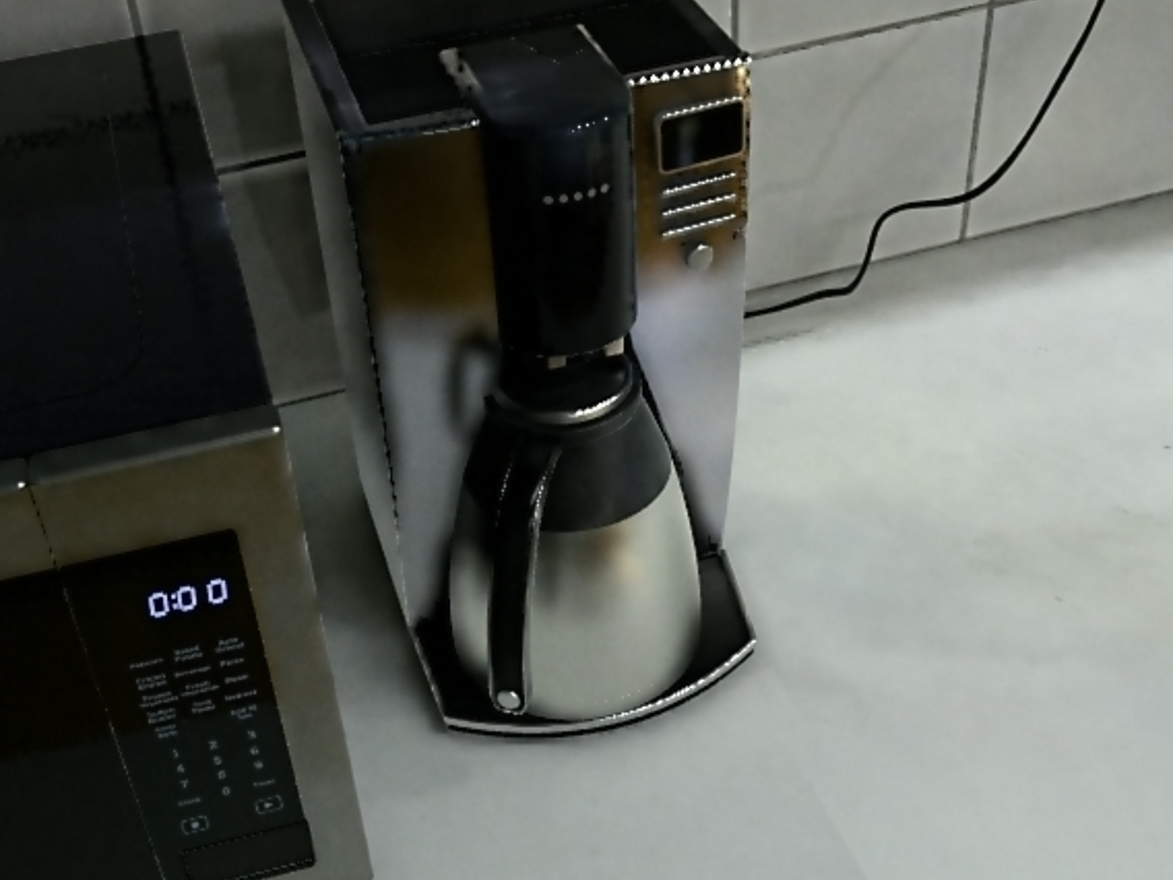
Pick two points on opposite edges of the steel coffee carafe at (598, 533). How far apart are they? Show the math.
Physical span ≈ 13.5 cm
Endpoints: (452, 533), (691, 533)
Span in pixels = 691 − 452 = 239 px
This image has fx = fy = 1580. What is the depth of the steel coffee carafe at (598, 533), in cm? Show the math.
Depth = focal length × physical span / span in pixels = 1580 × 13.5 / 239 = 89.2 cm
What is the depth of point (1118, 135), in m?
1.259
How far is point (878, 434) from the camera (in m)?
1.104
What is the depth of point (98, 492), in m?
0.629
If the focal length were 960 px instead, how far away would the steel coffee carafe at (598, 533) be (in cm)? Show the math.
Depth = focal length × physical span / span in pixels = 960 × 13.5 / 239 = 54.2 cm
